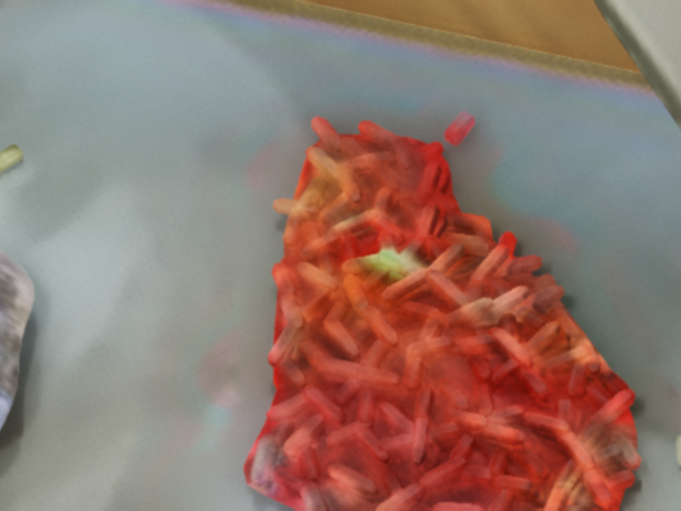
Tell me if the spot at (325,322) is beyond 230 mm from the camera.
Yes
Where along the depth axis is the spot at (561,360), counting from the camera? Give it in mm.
Around 549 mm
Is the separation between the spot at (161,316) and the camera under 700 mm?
Yes
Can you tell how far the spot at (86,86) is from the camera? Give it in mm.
Around 608 mm
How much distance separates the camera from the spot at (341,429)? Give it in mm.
Around 546 mm
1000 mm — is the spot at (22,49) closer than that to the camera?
Yes
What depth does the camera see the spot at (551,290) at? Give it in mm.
Around 559 mm
